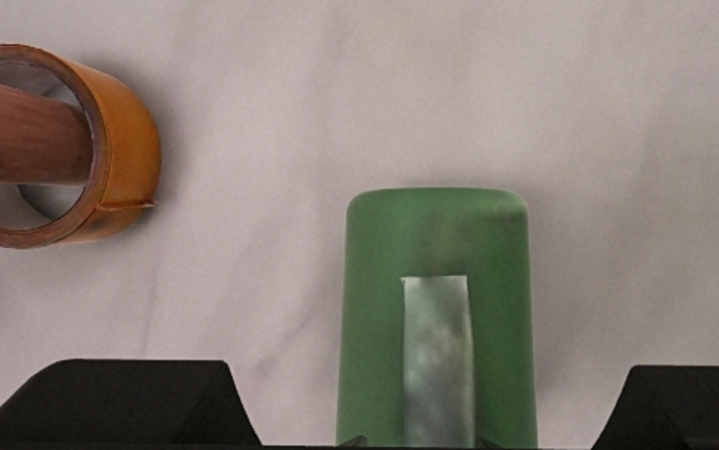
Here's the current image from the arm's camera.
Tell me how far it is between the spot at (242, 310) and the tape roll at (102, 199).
That's roughly 3.4 inches.

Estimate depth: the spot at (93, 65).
Close to 11.0 inches.

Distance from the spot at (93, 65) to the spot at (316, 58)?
Approximately 4.8 inches.

